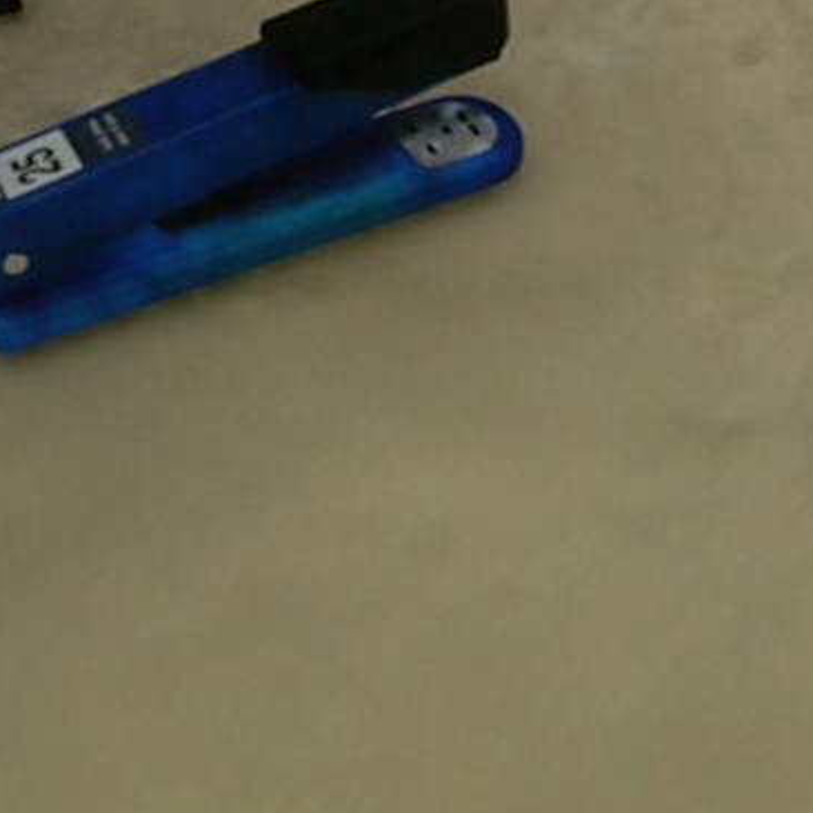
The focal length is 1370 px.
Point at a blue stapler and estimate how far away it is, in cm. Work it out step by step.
Pixel: (289, 105)
Edges: (208, 61), (280, 259)
Apparent size = sqrt((280 - 208)^2 + (259 - 61)^2) = 211 px
True size ≈ 5.2 cm
Depth = focal length * true size / apparent size = 1370 * 5.2 / 211 = 33.8 cm
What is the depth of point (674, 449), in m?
0.30
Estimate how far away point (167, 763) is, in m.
0.24
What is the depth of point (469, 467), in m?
0.30
